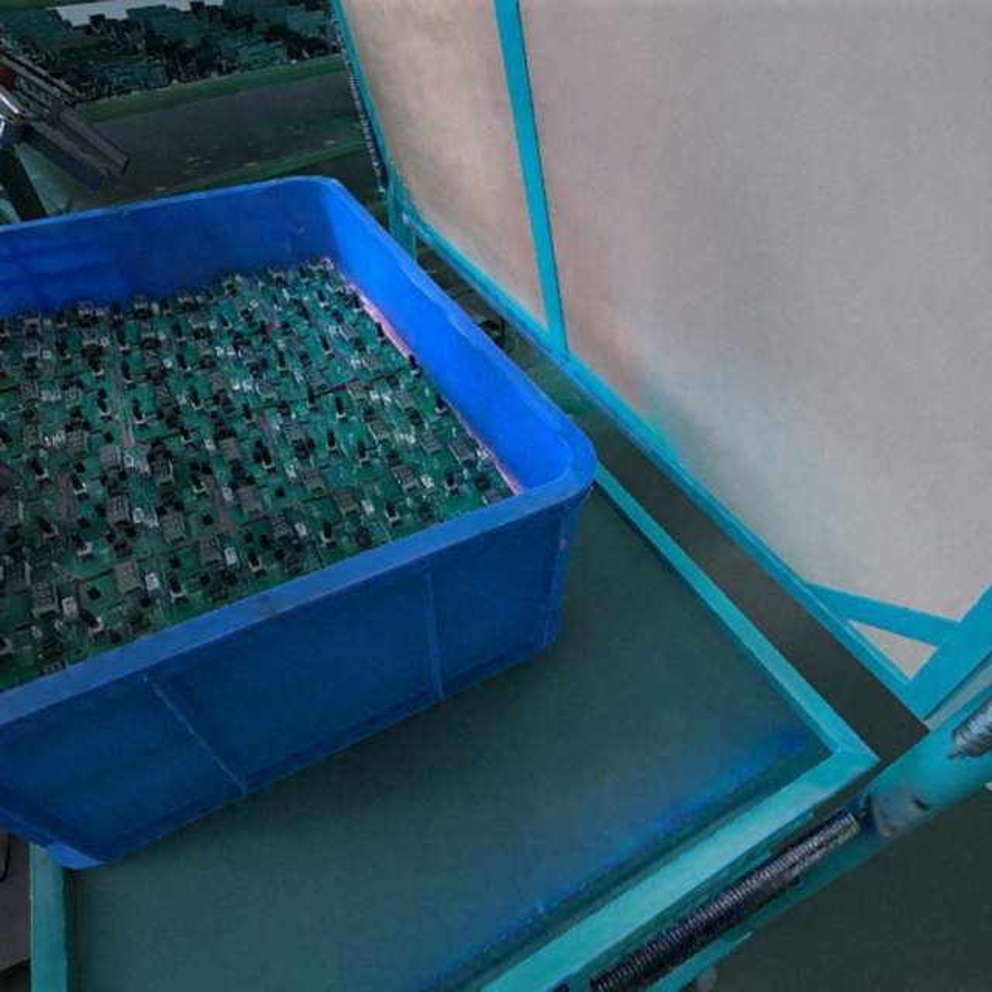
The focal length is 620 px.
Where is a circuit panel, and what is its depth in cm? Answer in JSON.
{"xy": [230, 461], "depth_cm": 53.1}
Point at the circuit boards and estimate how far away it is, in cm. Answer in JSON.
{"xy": [261, 50], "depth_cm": 96.5}
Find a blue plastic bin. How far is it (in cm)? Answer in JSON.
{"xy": [431, 609], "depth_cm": 39.1}
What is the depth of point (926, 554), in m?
0.319
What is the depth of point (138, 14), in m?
1.129
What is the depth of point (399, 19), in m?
0.573
